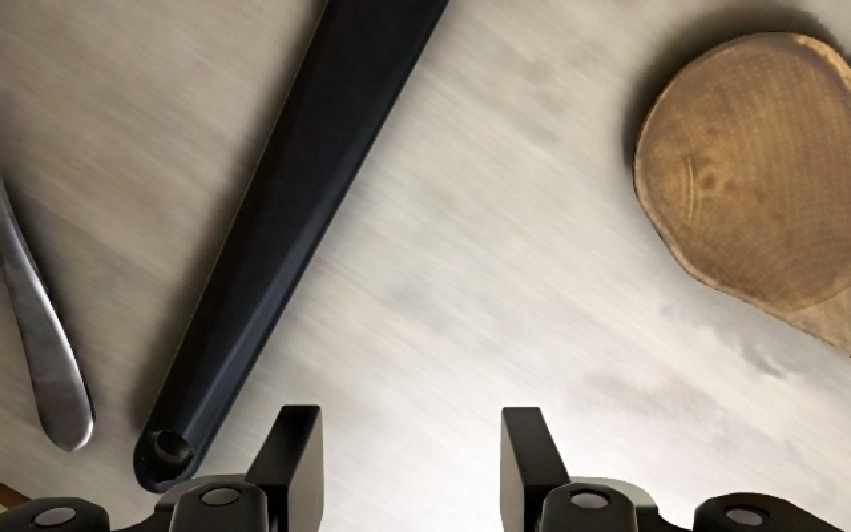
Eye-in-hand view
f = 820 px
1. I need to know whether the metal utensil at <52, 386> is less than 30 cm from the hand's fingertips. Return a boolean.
true
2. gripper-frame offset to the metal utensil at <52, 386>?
11.6 cm to the left, 2.0 cm down, 10.4 cm forward
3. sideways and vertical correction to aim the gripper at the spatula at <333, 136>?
2.3 cm to the left, 5.9 cm up
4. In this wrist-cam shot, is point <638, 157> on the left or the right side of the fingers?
right
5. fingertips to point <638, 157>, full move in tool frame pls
6.4 cm to the right, 5.3 cm up, 9.2 cm forward
